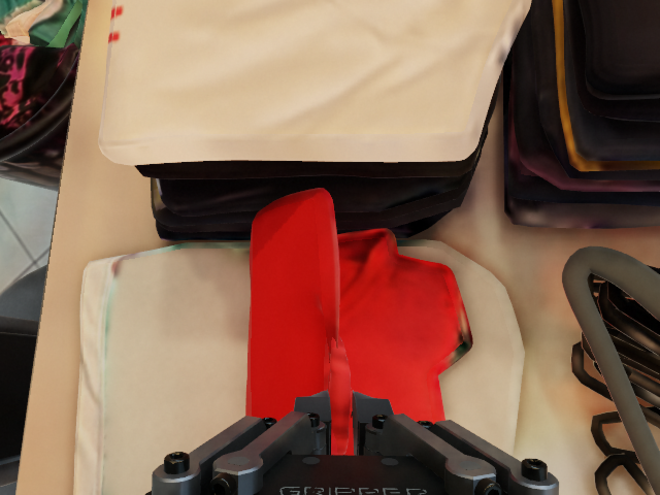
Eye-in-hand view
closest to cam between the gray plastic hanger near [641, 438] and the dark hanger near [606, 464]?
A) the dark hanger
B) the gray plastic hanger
B
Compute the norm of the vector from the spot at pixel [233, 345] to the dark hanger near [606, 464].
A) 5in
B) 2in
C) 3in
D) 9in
D
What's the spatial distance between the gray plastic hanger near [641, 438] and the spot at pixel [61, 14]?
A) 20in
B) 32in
B
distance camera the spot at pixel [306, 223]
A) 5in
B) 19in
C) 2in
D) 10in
D
